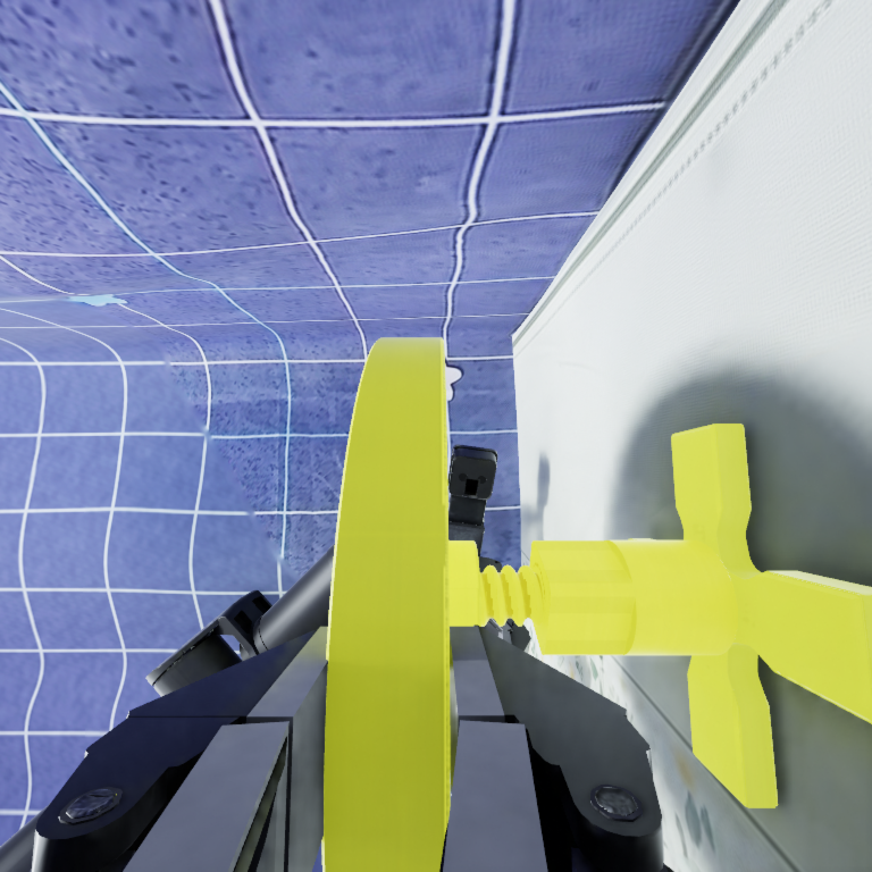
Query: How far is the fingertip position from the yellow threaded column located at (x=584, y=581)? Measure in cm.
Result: About 8.5 cm
